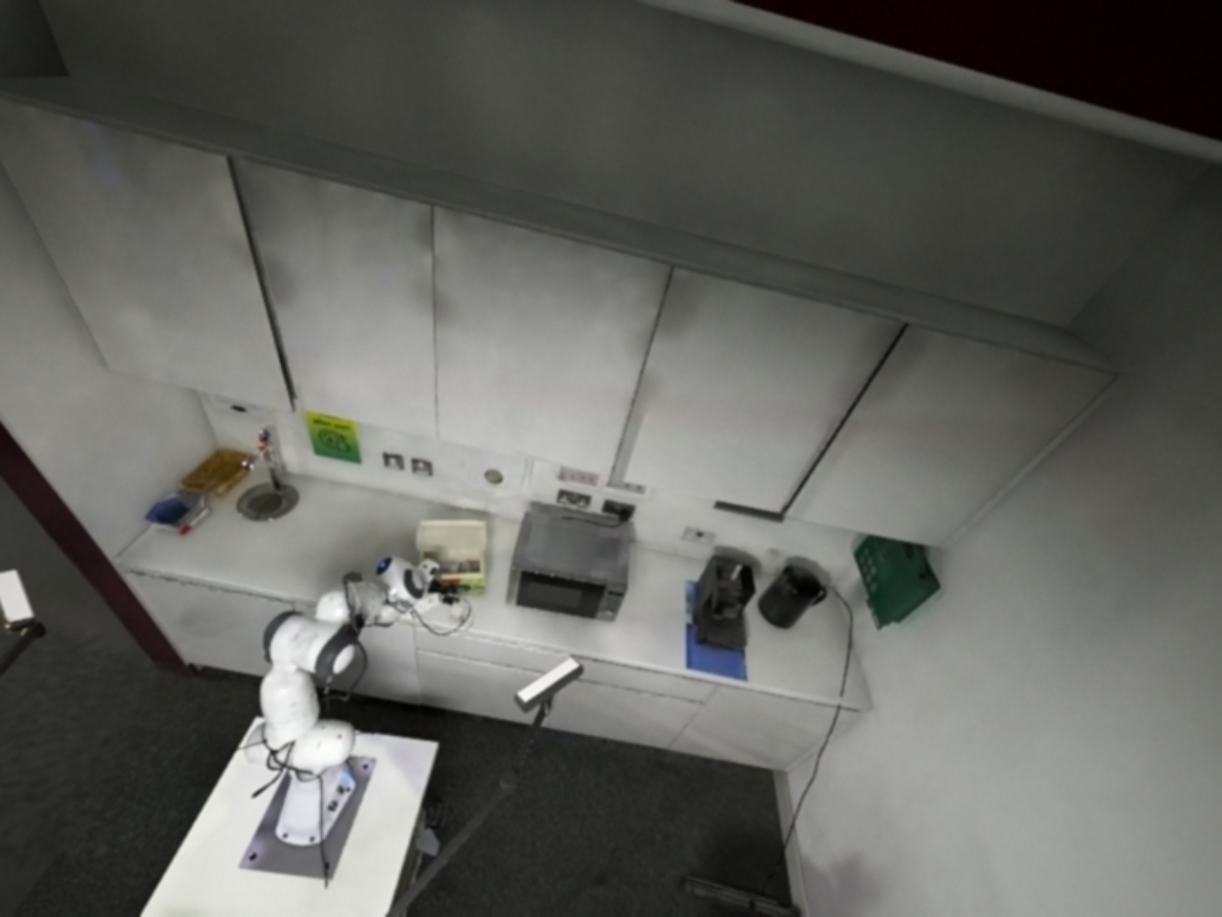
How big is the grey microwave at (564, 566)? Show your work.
Real span ≈ 43.2 cm
Endpoints: (513, 557), (627, 577)
Span in pixels = sqrt((627 - 513)^2 + (577 - 557)^2) = 116 px
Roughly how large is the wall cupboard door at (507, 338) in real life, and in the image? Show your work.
Real span ≈ 58.6 cm
Endpoints: (435, 320), (640, 372)
Span in pixels = sqrt((640 - 435)^2 + (372 - 320)^2) = 211 px
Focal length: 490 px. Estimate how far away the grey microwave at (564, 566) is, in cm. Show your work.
Distance from the camera = focal length * real span / span in pixels = 490 * 43.2 / 116 = 182.5 cm
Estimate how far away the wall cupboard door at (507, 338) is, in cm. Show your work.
Distance from the camera = focal length * real span / span in pixels = 490 * 58.6 / 211 = 136.1 cm
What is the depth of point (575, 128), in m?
1.27
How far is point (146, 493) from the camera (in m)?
1.82
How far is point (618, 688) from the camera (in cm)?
203.2
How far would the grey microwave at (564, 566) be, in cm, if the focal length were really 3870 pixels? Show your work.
Distance from the camera = focal length * real span / span in pixels = 3870 * 43.2 / 116 = 1441.2 cm
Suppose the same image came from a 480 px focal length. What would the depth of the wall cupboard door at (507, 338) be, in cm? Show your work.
Distance from the camera = focal length * real span / span in pixels = 480 * 58.6 / 211 = 133.3 cm
